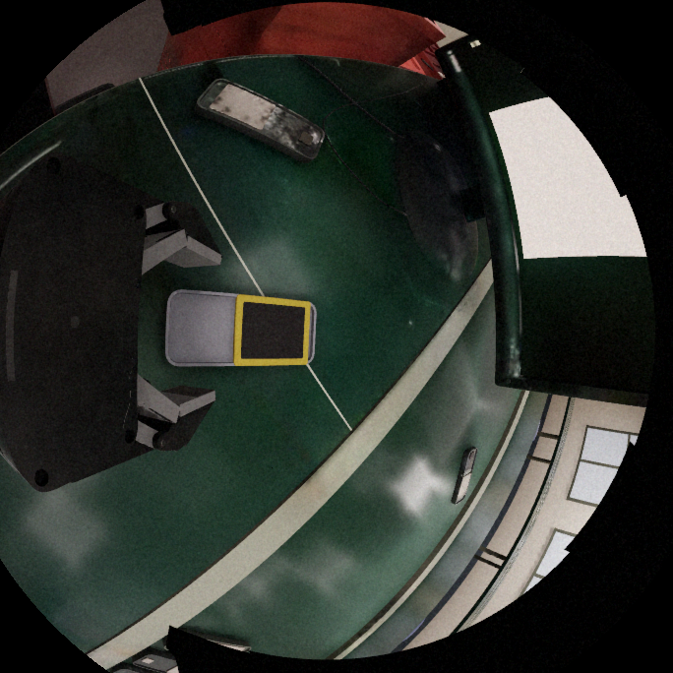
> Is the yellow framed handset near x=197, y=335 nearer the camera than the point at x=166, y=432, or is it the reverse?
point at x=166, y=432
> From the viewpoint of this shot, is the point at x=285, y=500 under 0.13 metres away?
no
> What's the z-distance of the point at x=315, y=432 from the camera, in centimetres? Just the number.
23.5
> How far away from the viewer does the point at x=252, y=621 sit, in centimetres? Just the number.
18.5
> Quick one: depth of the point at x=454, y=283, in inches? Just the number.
14.5
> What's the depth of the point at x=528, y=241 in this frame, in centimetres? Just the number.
23.9
